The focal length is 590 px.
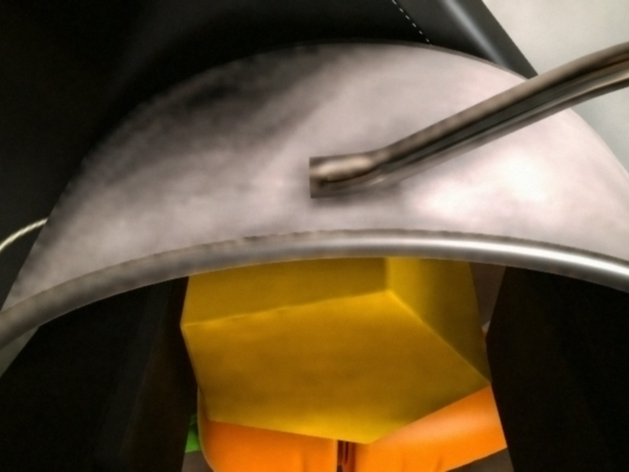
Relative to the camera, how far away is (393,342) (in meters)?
0.070

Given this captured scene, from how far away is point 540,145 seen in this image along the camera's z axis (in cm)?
6.9

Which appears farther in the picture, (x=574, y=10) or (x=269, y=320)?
(x=574, y=10)

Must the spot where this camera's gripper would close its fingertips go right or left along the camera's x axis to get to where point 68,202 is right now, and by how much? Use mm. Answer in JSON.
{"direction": "left", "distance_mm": 37}

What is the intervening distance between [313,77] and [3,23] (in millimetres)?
51

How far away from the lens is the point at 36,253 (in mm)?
75

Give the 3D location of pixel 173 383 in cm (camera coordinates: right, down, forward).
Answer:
(-1.8, 1.9, 7.5)

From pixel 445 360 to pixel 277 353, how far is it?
0.020m

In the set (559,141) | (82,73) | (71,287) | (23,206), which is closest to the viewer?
(71,287)

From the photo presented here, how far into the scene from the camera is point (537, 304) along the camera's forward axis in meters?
0.074

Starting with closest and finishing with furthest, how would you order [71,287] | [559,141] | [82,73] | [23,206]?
[71,287], [559,141], [82,73], [23,206]

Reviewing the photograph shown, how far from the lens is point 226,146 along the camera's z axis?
6.6 cm

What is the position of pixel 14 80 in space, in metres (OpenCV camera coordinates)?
(-0.049, -0.025, 0.096)

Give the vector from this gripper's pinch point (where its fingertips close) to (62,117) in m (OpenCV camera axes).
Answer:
(-0.048, -0.029, 0.010)

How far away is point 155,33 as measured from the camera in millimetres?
90

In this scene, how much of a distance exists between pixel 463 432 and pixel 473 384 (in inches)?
1.46

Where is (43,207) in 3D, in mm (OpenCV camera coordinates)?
(-53, -5, 115)

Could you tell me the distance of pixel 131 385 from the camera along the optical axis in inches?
2.43

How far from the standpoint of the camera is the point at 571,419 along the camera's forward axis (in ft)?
0.211

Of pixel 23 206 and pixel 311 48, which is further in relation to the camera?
pixel 23 206

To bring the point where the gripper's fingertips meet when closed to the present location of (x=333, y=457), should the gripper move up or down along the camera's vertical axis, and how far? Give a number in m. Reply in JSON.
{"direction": "down", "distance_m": 0.030}

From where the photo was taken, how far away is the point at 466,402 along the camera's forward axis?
0.109 meters

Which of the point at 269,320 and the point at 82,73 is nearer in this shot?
the point at 269,320

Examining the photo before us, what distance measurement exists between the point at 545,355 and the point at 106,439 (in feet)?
0.164

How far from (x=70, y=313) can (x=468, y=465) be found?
0.109 m

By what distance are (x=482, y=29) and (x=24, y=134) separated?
3.09 inches

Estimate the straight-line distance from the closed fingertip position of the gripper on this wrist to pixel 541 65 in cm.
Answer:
5.0
